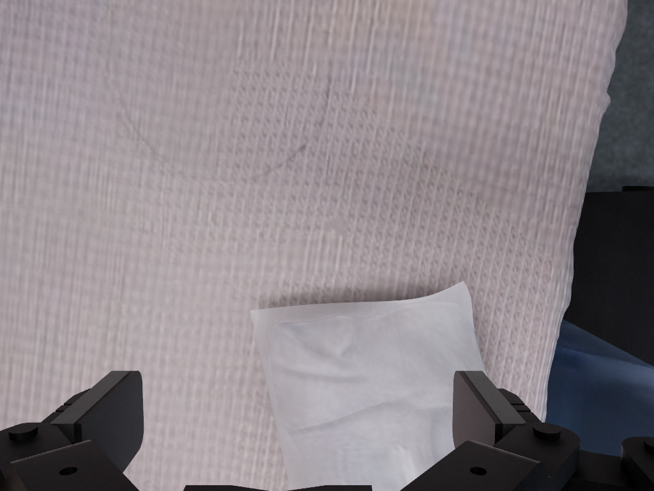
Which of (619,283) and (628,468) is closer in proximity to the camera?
(628,468)

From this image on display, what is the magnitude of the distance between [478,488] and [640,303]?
0.46 m

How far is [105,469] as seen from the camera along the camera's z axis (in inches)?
3.29

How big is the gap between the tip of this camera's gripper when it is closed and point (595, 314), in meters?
0.47

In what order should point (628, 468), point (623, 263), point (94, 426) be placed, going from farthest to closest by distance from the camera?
point (623, 263), point (94, 426), point (628, 468)

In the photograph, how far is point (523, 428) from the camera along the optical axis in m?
0.11

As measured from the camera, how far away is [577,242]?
1.943 feet

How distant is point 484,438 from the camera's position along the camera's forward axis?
0.12 meters

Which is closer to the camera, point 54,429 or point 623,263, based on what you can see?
point 54,429

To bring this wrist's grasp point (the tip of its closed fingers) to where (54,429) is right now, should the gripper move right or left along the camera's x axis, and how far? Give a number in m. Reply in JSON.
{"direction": "left", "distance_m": 0.046}

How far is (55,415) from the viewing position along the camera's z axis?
12.8cm

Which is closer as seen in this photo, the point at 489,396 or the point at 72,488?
the point at 72,488

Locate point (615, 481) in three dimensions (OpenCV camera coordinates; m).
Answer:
(0.052, 0.042, 0.099)

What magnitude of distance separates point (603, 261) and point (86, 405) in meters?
0.52

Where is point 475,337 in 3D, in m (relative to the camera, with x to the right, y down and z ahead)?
(0.107, 0.067, 0.399)

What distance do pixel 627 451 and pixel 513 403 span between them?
0.04 m

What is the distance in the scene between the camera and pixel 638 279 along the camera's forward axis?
0.47m

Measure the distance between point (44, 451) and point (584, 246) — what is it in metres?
0.57

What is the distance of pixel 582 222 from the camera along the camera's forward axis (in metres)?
0.59

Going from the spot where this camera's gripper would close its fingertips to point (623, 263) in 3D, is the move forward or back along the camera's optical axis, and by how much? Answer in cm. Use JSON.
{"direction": "forward", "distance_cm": 34.0}

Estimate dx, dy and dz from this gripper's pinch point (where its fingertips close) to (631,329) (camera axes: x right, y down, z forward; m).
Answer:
(0.270, 0.029, 0.317)

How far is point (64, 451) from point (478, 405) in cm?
8.6

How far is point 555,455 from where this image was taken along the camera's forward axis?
9.8cm

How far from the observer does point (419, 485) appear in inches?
3.11

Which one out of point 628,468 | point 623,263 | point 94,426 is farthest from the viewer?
point 623,263

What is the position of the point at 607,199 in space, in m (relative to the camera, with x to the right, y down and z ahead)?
(0.272, -0.045, 0.535)
